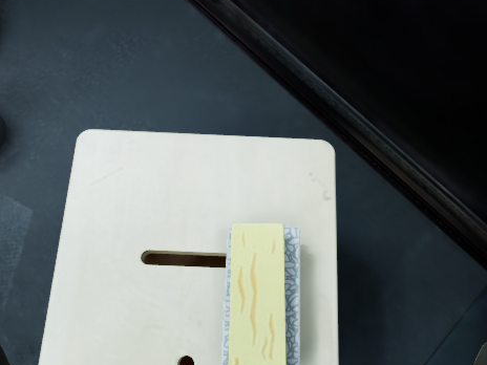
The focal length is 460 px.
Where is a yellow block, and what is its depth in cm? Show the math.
Position in the image: (259, 361)
Edge pixels: (230, 308), (285, 308)
Size in pixels = 285 − 230 = 55 px
Physical size ≈ 2.5 cm
Distance from the camera = focal length × physical size / size in pixels = 460 × 2.5 / 55 = 20.9 cm
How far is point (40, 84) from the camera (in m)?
0.404
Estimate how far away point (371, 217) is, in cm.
37.4
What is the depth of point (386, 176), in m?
0.380
